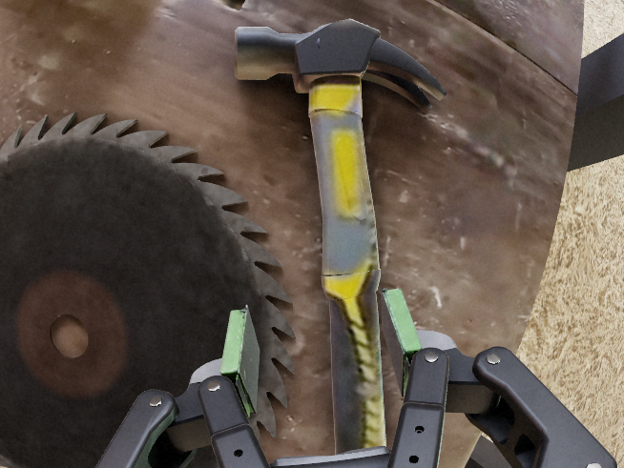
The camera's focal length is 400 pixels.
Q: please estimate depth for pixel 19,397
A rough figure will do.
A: Looks like 0.19 meters.
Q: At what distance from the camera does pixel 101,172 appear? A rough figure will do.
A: I'd say 0.21 meters.
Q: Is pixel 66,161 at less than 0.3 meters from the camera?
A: Yes.
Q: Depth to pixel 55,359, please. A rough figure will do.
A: Pixel 55,359 sits about 0.20 meters away.
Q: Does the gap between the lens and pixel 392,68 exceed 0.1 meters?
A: Yes.
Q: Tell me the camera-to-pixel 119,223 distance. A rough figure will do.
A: It's about 0.21 meters away.
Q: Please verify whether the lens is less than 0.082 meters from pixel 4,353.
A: No.
